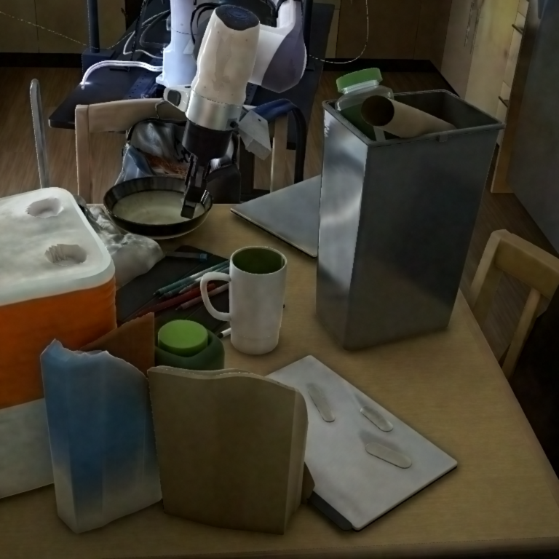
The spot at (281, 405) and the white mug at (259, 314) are 0.37 m apart.
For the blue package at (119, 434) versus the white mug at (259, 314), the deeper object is the white mug.
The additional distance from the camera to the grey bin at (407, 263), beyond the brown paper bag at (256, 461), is 0.32 m.
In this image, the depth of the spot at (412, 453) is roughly 1.18 m.
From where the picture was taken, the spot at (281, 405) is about 0.95 m away.
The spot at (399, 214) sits 1.26 m from the camera.
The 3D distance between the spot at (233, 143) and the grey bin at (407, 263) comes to 0.68 m.
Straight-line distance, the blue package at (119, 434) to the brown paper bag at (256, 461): 0.16 m.
